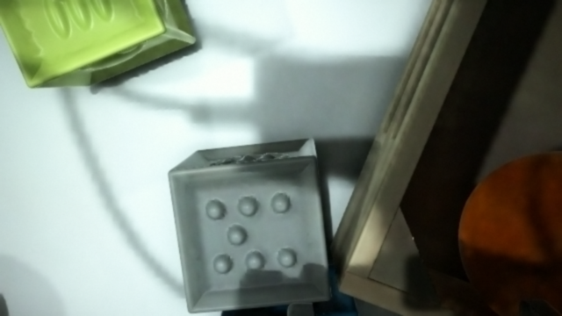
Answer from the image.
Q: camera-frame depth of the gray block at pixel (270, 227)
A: roughly 0.204 m
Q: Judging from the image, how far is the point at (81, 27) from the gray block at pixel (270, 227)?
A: roughly 0.098 m
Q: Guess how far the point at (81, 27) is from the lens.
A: roughly 0.195 m
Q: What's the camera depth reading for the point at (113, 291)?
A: roughly 0.263 m
